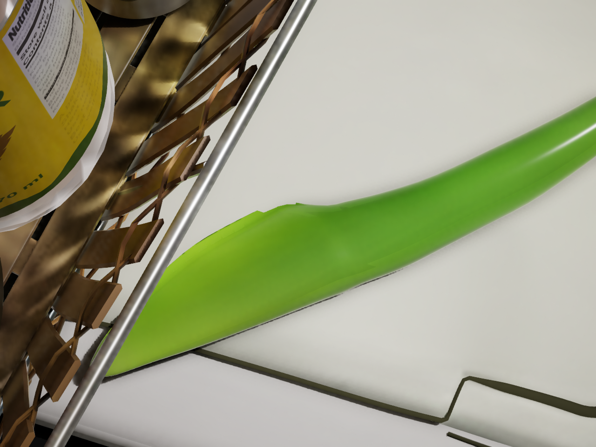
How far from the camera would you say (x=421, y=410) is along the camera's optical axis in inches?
20.14

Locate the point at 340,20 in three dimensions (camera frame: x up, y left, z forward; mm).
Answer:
(53, -11, 528)

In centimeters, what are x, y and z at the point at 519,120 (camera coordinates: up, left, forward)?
(2.6, -5.6, 51.9)

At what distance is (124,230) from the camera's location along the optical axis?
46.5 centimetres

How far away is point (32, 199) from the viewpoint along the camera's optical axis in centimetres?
48.8

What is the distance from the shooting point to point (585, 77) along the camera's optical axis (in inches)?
20.47

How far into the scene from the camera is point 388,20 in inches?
20.74

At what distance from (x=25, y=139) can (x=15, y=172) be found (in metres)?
0.014

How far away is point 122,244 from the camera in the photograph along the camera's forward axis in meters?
0.436

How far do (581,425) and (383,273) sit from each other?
6.2 cm

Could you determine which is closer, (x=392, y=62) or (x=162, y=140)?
(x=162, y=140)

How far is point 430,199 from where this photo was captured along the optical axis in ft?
1.647

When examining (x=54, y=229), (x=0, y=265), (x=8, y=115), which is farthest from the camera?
(x=54, y=229)

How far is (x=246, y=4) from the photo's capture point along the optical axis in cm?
50.1

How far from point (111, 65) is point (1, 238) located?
0.052 meters

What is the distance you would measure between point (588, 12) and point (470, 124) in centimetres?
4.2
